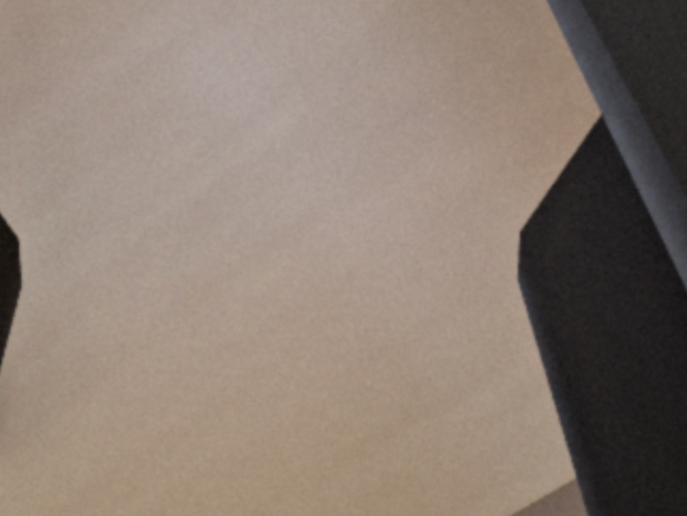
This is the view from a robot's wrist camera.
1. In this picture, how far from the camera is pixel (632, 442)? A rough figure will do.
8 cm
2. How far apart, point to point, are pixel (619, 369) and pixel (651, 506)? A rough figure will do.
1 cm
3. Pixel (591, 76) to pixel (668, 328), how far? A rough figure will do.
1 cm
4. Give me the depth of pixel (619, 369). A rough figure will do.
9 cm
5. Check whether the distance from the camera to pixel (651, 506) is below 13 cm. Return a boolean.
true
6. Estimate the camera's range to pixel (591, 76). A rough figure will do.
8 cm
7. Is pixel (668, 328) less than 4 cm away from where the picture was taken? Return a boolean.
false
8. Along the viewing direction, how far away is pixel (681, 73)? A rough figure will do.
8 cm
